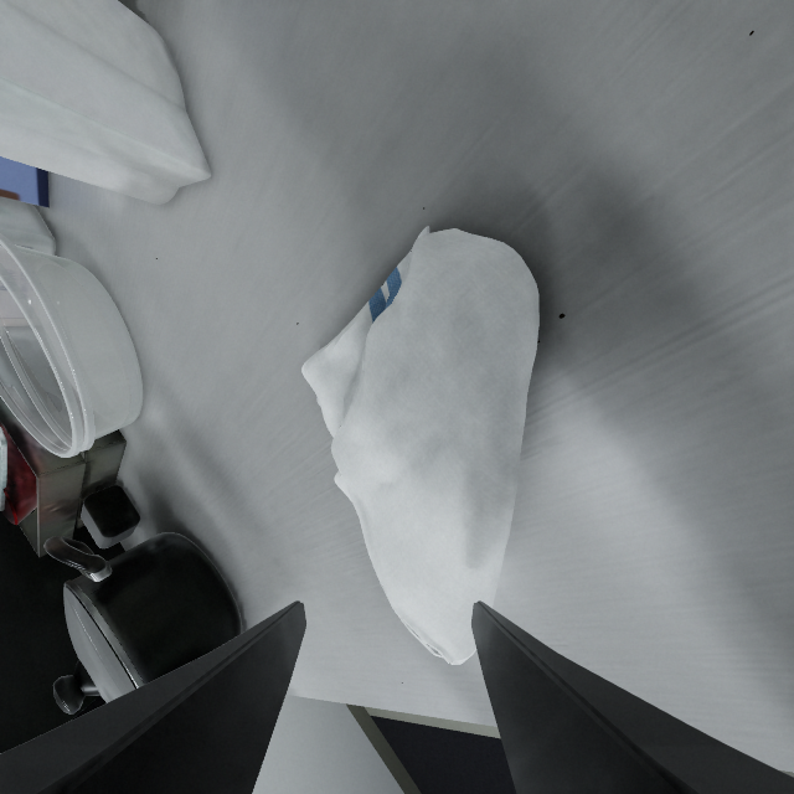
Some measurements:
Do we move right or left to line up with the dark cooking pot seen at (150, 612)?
Looks like left.
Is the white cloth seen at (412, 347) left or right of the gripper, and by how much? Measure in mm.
Close to 9 mm to the right.
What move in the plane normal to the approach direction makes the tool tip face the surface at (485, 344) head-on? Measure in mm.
Adjust 35 mm to the right and 86 mm up.
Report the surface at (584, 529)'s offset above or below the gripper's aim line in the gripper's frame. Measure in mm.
The gripper's vertical error to the surface at (584, 529), expressed in its own frame, is 15 mm down.
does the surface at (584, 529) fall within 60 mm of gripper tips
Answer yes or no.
No
